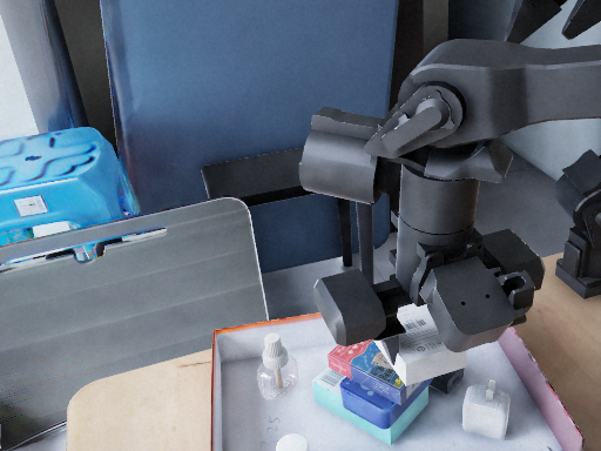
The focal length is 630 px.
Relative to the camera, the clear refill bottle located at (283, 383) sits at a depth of 0.682 m.
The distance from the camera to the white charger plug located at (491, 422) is 0.610 m.
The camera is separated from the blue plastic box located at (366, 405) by 0.604 m.
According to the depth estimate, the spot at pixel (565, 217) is 1.716 m from the camera.
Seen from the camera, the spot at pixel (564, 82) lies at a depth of 0.374 m.
